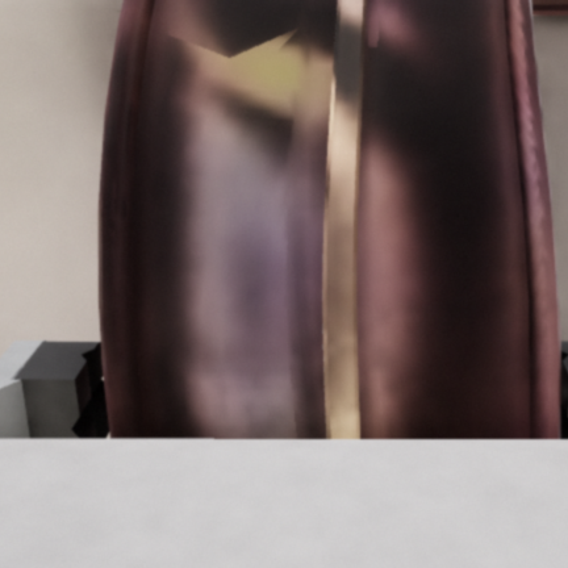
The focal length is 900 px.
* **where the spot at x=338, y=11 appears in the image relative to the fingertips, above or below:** above
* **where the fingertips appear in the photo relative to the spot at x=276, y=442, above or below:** above
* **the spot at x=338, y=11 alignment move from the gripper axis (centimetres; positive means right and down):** (0.2, -6.1)
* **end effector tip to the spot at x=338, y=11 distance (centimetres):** 6.2
